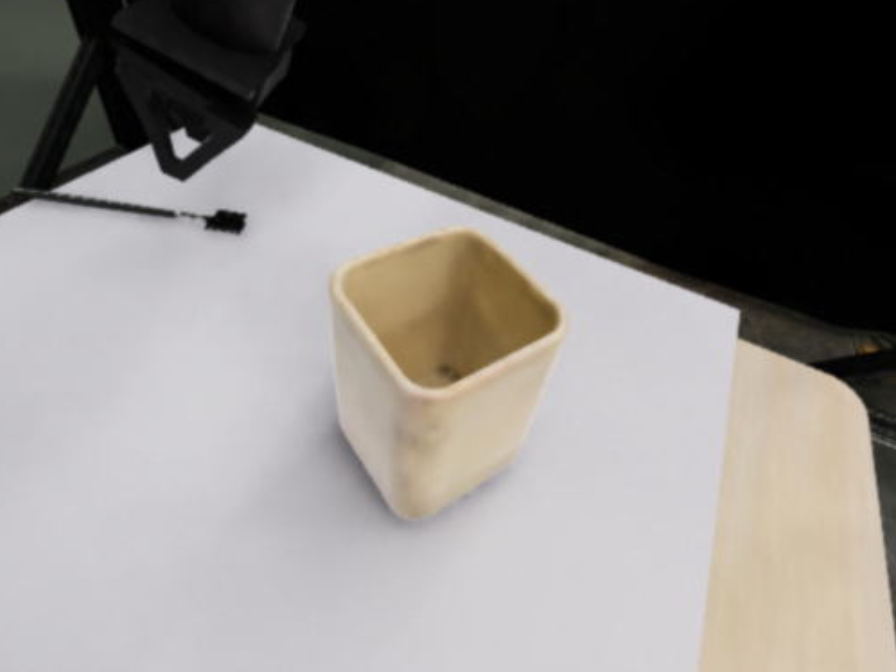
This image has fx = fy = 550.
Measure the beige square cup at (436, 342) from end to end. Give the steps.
True size ≈ 12.3 cm
Edge pixels: (378, 249), (511, 461)
Size in the image = √((511 - 378)² + (461 - 249)²) = 250 px
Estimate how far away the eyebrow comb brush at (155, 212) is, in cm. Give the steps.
True size ≈ 16.2 cm
Edge pixels: (11, 193), (245, 224)
Size in the image = √((245 - 11)² + (224 - 193)²) = 236 px
Depth = focal length · true size / size in the image = 550 · 16.2 / 236 = 37.8 cm
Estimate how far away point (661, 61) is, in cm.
124.3
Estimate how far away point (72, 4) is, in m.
1.31
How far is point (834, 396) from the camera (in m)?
0.39
